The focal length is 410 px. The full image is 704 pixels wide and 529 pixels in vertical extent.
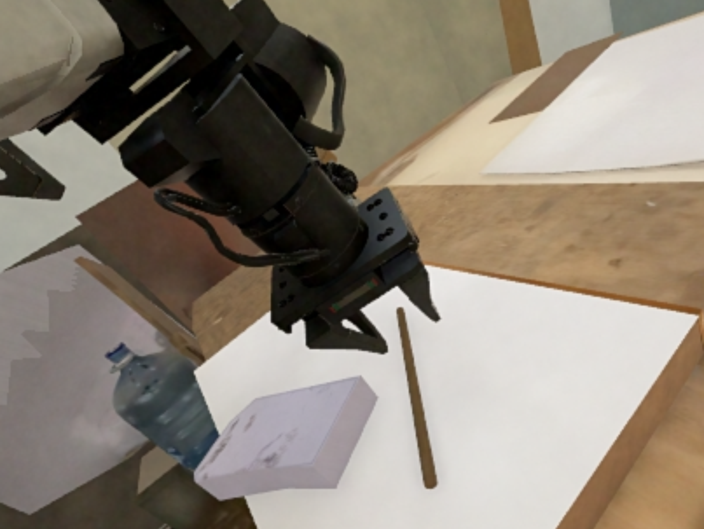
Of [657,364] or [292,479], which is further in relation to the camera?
[292,479]

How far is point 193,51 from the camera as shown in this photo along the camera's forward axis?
0.578 feet

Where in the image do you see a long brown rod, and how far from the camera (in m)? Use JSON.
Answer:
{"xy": [407, 346], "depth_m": 0.376}

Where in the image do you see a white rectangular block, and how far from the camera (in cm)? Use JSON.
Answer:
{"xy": [268, 449], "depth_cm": 33.0}

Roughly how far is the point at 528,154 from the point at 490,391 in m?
0.906

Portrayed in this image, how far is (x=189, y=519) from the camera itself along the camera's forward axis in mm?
1361

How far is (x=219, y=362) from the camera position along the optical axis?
61.6cm

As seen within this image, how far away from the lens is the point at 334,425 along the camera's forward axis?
1.009 feet

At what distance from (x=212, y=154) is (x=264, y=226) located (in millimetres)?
44

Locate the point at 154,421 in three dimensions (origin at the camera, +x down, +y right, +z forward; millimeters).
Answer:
(432, -510, 1163)

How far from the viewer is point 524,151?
1.057m

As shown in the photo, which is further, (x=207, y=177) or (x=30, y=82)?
(x=207, y=177)

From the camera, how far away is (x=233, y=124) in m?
0.197

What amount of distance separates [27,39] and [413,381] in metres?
0.290

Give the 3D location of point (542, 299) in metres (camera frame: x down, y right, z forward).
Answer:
(0.033, 0.170, 0.335)

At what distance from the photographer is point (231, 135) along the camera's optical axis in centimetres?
19.8

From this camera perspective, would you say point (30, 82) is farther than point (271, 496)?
No

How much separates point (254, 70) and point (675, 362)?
0.304 meters

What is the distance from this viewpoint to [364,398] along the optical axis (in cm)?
33.8
